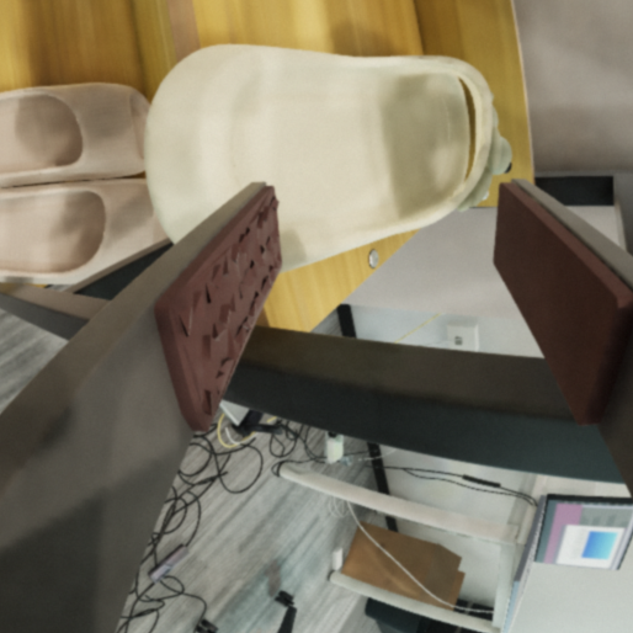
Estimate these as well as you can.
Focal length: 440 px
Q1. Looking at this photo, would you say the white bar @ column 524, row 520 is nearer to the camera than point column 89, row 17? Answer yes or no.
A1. no

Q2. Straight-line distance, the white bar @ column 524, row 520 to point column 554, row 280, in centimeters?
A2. About 107.2 centimeters apart.

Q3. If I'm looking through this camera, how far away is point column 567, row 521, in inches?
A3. Around 35.8 inches.

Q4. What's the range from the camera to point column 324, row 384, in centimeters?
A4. 13.8 centimeters from the camera.

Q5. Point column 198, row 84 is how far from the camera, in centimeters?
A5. 11.5 centimeters from the camera.

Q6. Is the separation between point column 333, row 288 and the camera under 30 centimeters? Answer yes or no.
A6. yes

